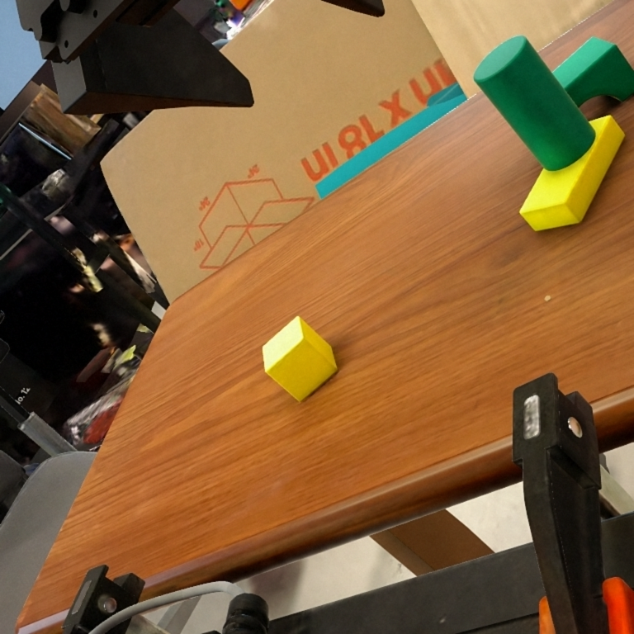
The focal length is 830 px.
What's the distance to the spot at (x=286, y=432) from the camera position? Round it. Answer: about 46 cm
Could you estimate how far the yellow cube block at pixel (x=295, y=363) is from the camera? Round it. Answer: about 46 cm
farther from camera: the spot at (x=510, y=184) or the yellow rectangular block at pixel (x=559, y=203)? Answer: the spot at (x=510, y=184)
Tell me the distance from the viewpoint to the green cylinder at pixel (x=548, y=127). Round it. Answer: about 39 cm
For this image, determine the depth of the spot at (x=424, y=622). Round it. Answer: about 31 cm
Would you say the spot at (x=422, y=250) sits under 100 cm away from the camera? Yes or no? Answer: yes
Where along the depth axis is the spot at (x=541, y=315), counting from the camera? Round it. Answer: about 37 cm
